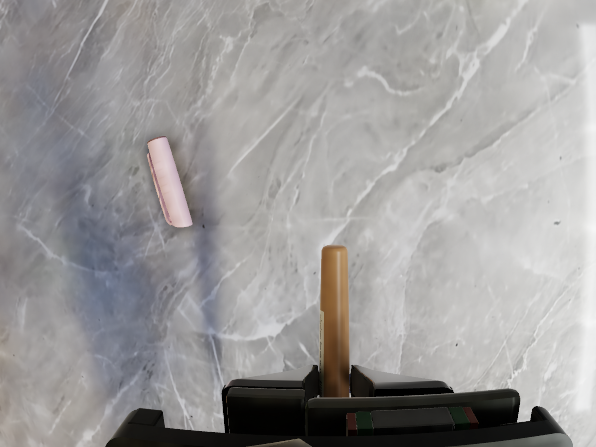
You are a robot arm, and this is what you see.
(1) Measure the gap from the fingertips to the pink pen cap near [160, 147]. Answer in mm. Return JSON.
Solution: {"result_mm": 183}
